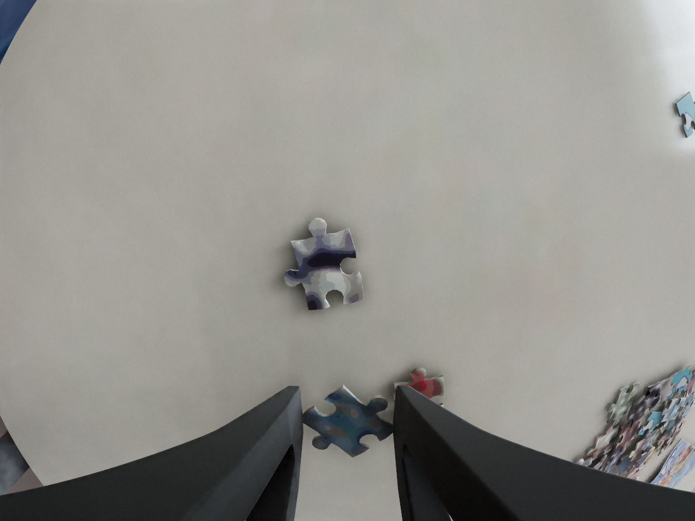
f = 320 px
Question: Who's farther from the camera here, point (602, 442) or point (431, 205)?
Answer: Point (602, 442).

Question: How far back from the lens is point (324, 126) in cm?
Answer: 7.7 cm.

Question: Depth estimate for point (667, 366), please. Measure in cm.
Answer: 9.8 cm.

